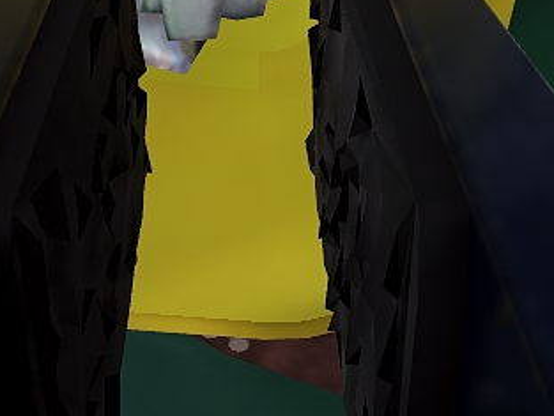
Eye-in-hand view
Input: Distance of pixel x=307, y=18 from the lens?
Output: About 14.2 cm
Input: If you stretched a string from pixel x=300, y=328 straight to pixel x=259, y=335, how long would it be?
Output: About 0.4 cm
Input: How much is the distance from pixel x=508, y=280 to pixel x=303, y=264?
Output: About 7.7 cm
Input: How far apart are pixel x=117, y=23 and pixel x=307, y=18 in real space, point to point?
Output: About 7.4 cm
Input: Which has the larger depth value, pixel x=303, y=264 or pixel x=27, y=30?
Output: Pixel x=303, y=264
